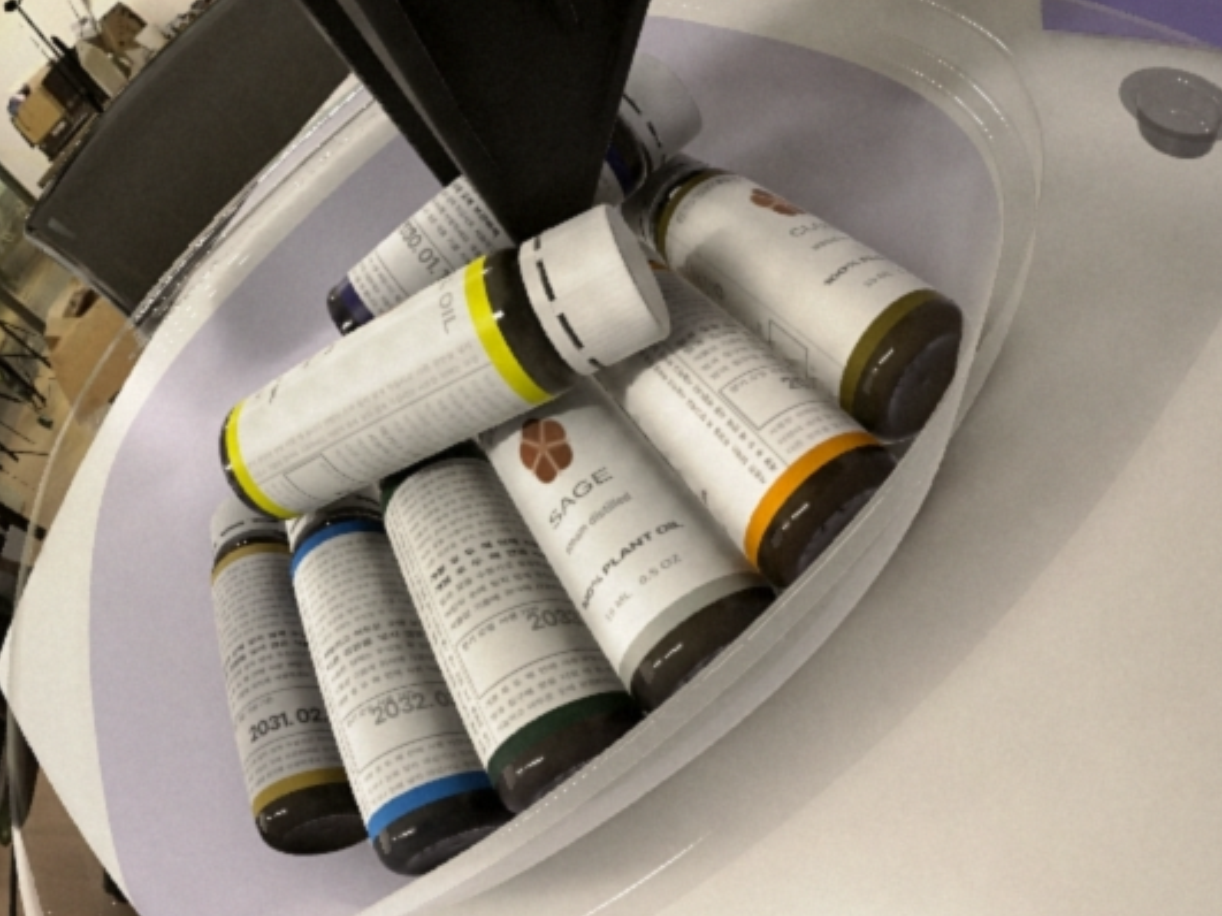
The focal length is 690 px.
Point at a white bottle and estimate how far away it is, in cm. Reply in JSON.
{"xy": [486, 321], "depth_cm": 9.0}
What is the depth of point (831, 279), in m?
0.095
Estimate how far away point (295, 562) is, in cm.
11.5
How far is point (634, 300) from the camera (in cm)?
8.8
